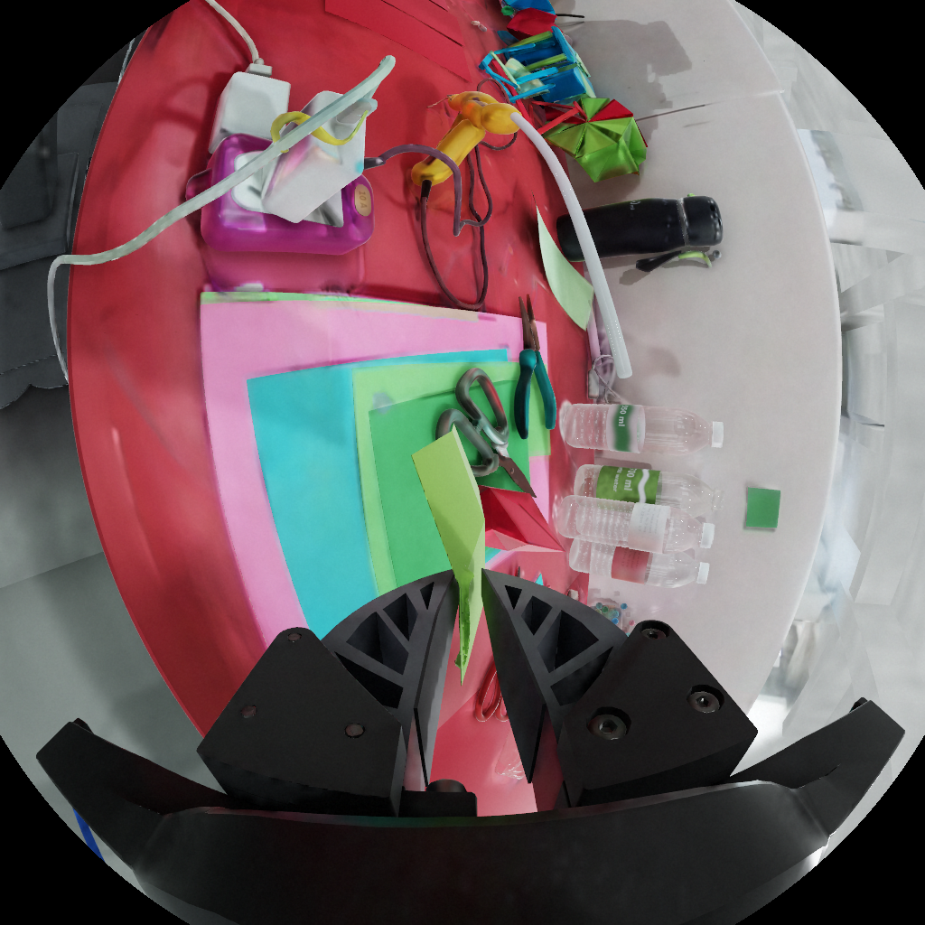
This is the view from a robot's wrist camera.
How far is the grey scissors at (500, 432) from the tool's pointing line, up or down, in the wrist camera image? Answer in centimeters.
3.5 centimetres up.

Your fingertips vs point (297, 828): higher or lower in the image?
Higher.

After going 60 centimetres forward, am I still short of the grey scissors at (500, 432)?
No.

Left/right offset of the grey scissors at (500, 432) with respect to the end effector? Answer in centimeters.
3.5 centimetres right.

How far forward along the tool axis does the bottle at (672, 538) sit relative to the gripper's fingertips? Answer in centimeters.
26.7 centimetres.

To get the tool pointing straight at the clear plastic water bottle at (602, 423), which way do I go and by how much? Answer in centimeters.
18.1 centimetres right / 3.8 centimetres up.

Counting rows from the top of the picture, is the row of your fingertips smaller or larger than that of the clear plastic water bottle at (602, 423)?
Larger.

